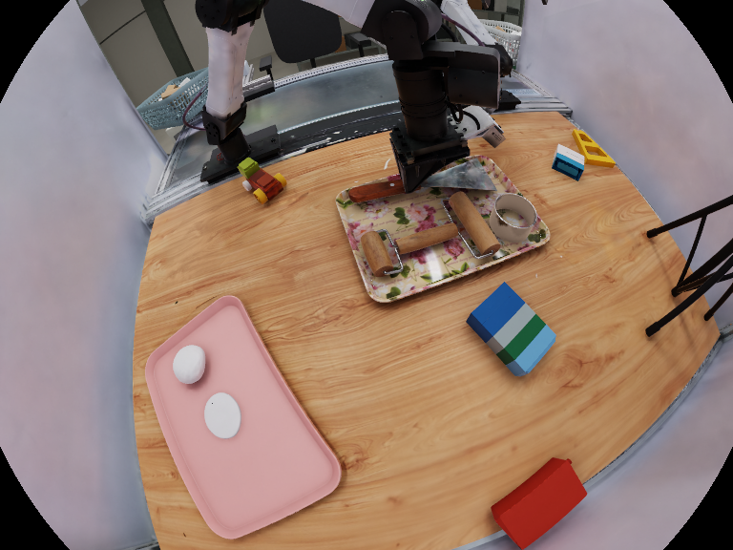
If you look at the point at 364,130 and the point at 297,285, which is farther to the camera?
the point at 364,130

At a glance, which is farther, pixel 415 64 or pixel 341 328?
pixel 341 328

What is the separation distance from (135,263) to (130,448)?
1.323ft

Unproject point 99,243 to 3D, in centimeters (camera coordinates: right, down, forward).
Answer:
(-54.4, -6.3, 38.1)

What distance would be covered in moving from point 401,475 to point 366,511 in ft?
0.20

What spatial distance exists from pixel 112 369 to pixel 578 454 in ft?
2.47

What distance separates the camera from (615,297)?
313 millimetres

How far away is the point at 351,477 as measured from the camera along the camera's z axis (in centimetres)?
26.1

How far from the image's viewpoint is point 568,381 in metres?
0.28

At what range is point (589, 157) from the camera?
0.44 meters

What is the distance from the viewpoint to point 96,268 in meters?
0.36

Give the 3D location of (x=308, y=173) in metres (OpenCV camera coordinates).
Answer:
(-0.112, -0.197, 0.509)

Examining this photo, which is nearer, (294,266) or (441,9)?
(294,266)

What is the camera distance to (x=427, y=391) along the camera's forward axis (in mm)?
302

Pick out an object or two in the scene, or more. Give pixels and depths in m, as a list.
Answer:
- wooden rolling pin (412, 241): 0.367 m
- scraper (469, 177): 0.432 m
- red toy car (248, 167): 0.469 m
- black music stand (674, 313): 0.223 m
- red block (539, 492): 0.194 m
- pink tray (240, 477): 0.263 m

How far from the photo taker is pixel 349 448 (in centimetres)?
27.9

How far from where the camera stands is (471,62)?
0.21 meters

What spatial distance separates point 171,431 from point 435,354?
1.296ft
